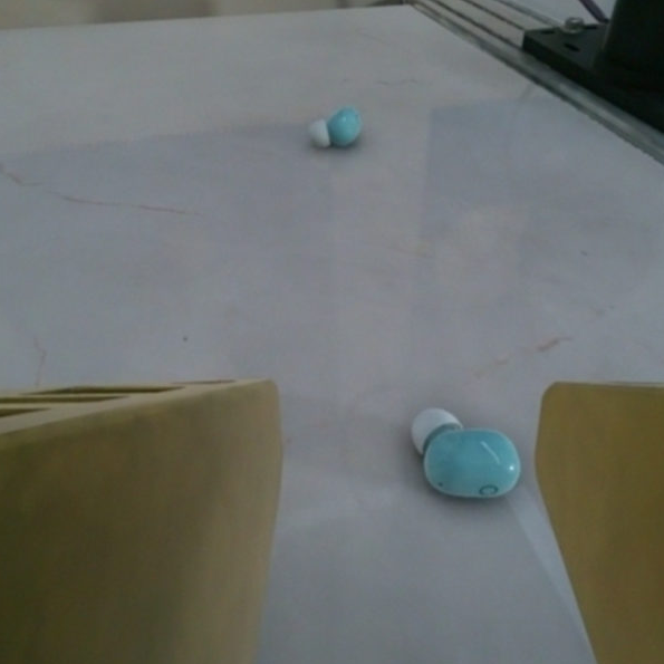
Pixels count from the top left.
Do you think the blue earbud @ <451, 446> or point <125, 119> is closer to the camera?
The blue earbud @ <451, 446>.
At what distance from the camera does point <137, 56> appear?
39.0 cm.
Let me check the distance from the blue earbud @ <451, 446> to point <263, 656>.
5.7 cm.
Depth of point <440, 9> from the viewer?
49.5 cm.
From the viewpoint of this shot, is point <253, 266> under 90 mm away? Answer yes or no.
No.
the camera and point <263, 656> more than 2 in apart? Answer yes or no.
Yes.
